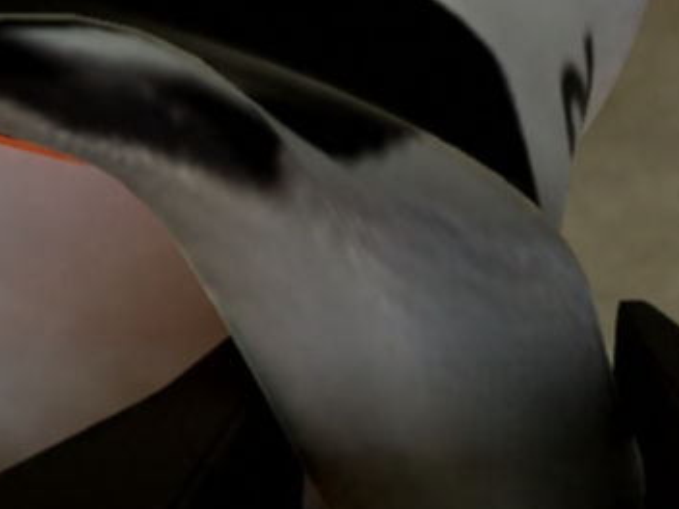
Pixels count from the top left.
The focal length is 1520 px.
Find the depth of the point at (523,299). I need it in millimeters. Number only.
120
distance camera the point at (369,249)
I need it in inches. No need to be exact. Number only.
5
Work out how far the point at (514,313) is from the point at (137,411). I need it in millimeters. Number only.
30
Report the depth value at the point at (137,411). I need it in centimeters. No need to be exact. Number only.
11
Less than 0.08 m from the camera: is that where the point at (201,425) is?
No.
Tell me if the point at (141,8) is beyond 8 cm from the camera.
Yes.
